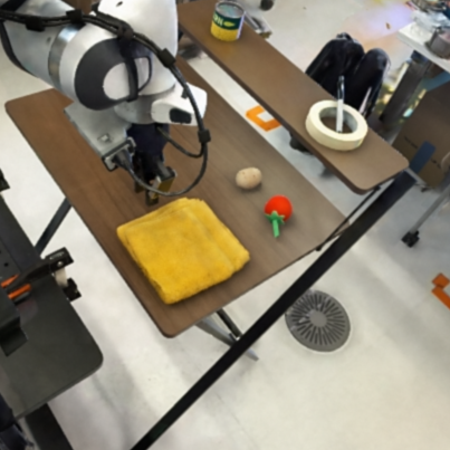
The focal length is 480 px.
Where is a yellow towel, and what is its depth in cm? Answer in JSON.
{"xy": [187, 228], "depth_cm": 86.8}
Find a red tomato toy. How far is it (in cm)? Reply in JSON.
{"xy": [280, 214], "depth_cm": 89.8}
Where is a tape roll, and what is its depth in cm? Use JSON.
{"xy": [351, 142], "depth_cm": 87.9}
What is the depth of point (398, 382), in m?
1.548
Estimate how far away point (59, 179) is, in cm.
91.5
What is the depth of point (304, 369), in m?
1.523
